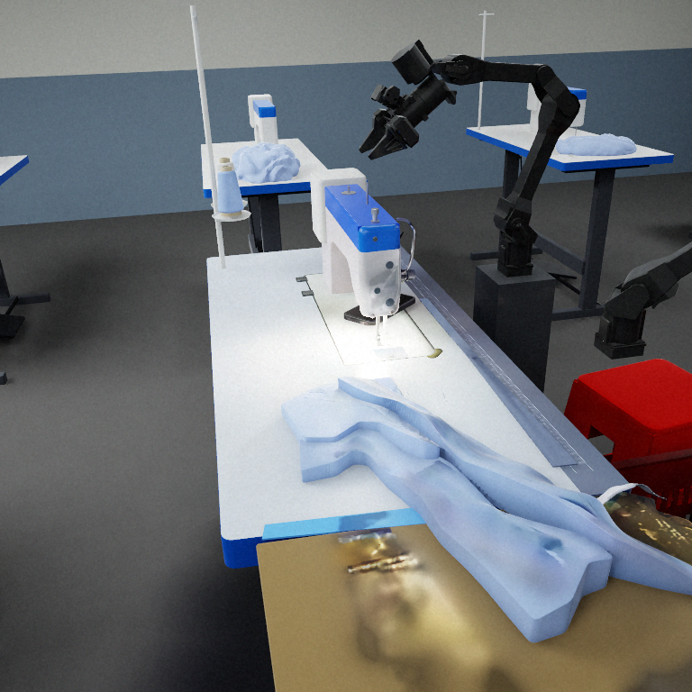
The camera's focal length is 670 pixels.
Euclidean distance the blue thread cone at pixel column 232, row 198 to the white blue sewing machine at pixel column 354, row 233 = 1.6 ft
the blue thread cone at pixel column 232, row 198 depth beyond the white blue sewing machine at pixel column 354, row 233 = 1.2 ft
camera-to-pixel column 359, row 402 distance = 3.3 ft
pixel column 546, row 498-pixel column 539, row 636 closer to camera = pixel column 539, row 636
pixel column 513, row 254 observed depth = 5.1 ft
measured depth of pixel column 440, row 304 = 4.7 ft
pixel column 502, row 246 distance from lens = 5.1 ft
